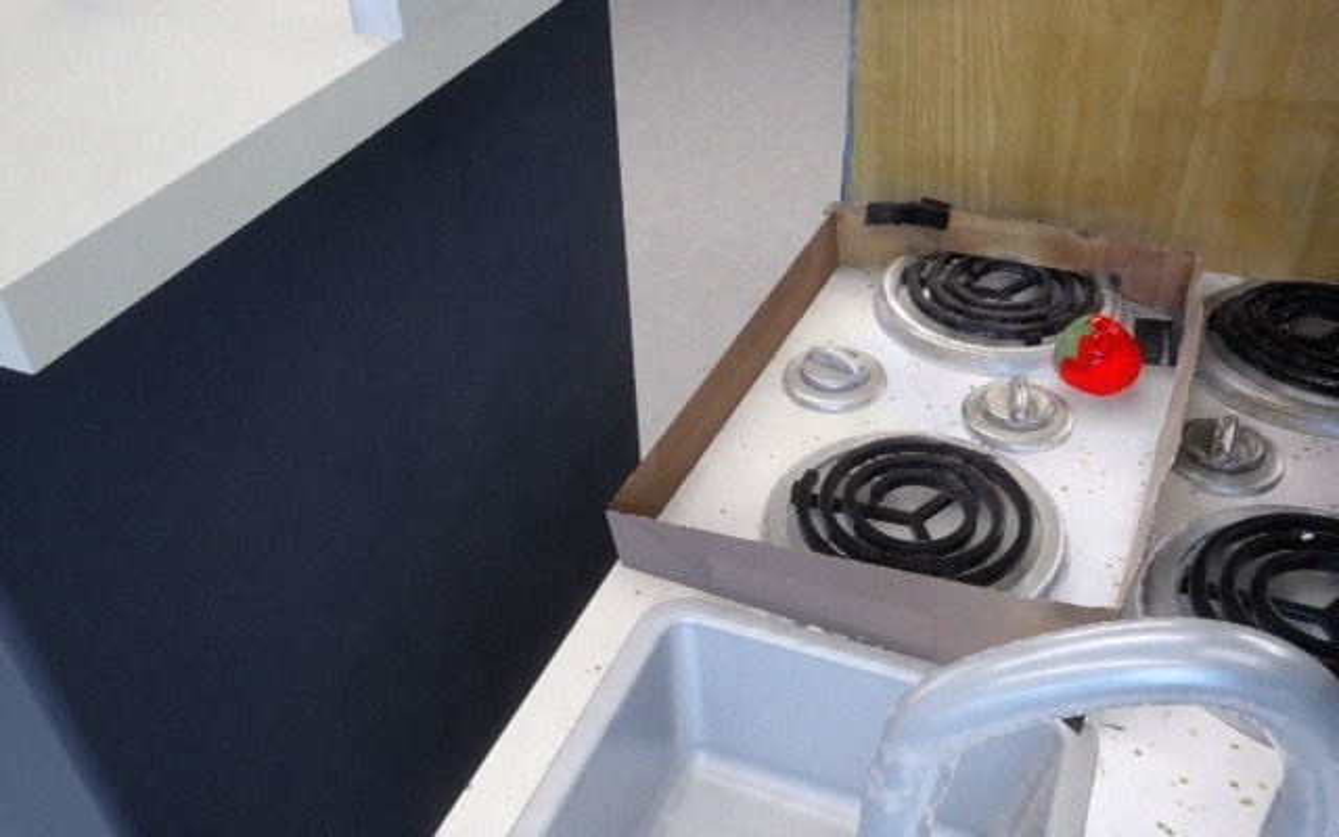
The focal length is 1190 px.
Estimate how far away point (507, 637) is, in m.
0.786
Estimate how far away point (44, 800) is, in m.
0.497
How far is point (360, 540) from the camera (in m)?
0.600
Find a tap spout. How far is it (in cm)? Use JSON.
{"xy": [1028, 674], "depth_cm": 25.1}
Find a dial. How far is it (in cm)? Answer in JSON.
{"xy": [819, 369], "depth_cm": 62.3}
